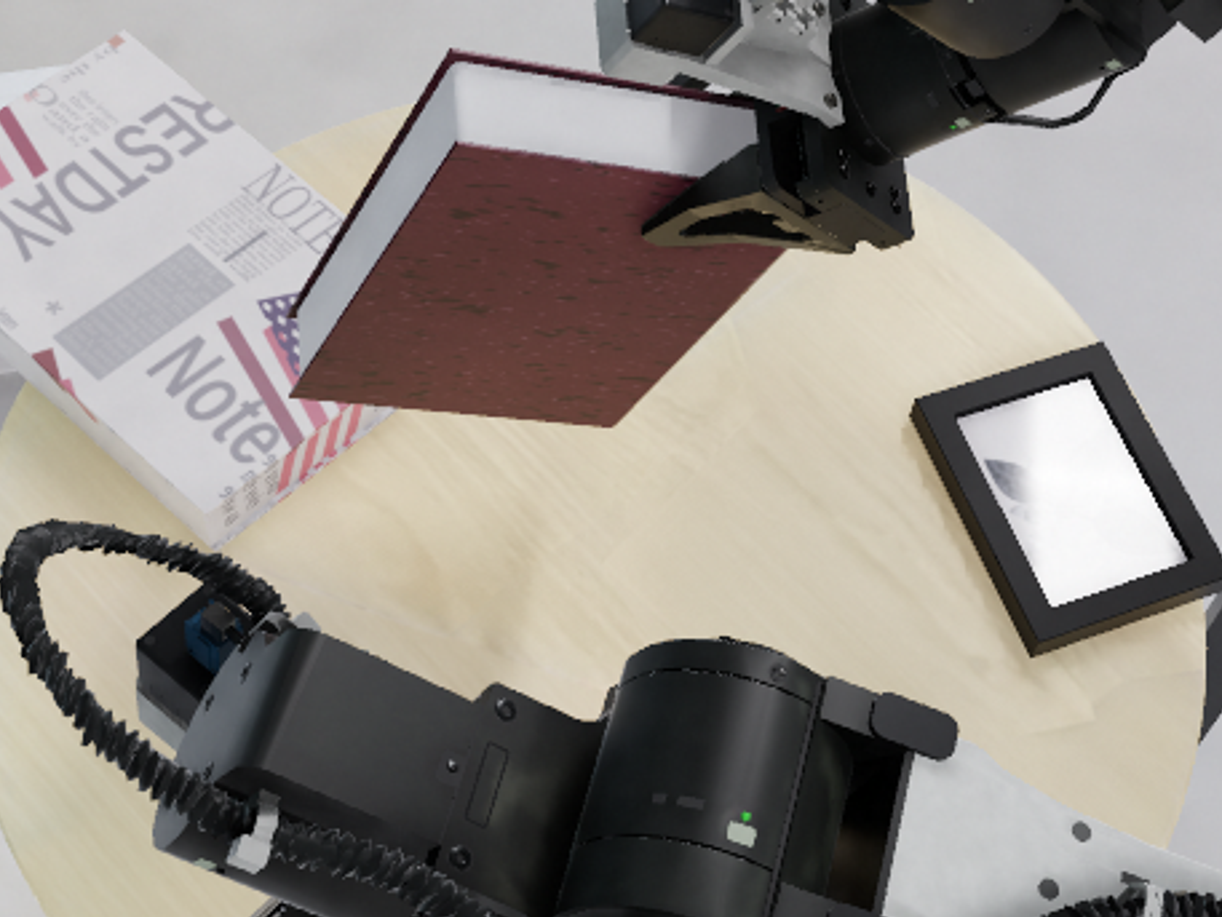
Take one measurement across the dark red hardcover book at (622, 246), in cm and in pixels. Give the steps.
True span ~ 18.0 cm
Edges: (345, 221), (777, 261)
Apparent span = sqrt((777 - 345)**2 + (261 - 221)**2) = 434 px
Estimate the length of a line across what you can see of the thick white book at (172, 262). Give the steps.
True span ~ 17.2 cm
Edges: (48, 398), (272, 154)
Apparent span = sqrt((272 - 48)**2 + (398 - 154)**2) = 331 px
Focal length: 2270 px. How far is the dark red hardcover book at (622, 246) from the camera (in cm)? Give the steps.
Depth = focal length * true span / apparent span = 2270 * 18.0 / 434 = 94.1 cm
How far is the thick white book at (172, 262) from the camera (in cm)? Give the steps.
Depth = focal length * true span / apparent span = 2270 * 17.2 / 331 = 118.0 cm
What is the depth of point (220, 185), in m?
1.164
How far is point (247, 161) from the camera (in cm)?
117.3
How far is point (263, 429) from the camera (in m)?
1.095
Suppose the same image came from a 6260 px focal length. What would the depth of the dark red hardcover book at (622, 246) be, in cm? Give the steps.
Depth = focal length * true span / apparent span = 6260 * 18.0 / 434 = 259.6 cm
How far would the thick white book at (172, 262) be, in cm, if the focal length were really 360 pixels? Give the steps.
Depth = focal length * true span / apparent span = 360 * 17.2 / 331 = 18.7 cm
